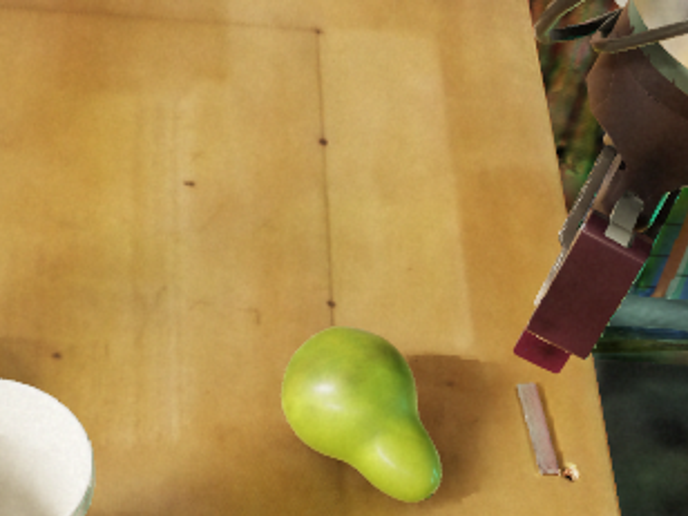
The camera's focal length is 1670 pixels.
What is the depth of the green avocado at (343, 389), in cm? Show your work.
Physical size ≈ 8.3 cm
Opposite edges: (290, 357), (435, 446)
Apparent size = sqrt((435 - 290)^2 + (446 - 357)^2) = 170 px
Depth = focal length * physical size / apparent size = 1670 * 8.3 / 170 = 81.5 cm
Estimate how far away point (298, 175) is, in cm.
96.4
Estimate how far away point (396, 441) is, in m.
0.807
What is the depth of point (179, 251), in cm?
90.5
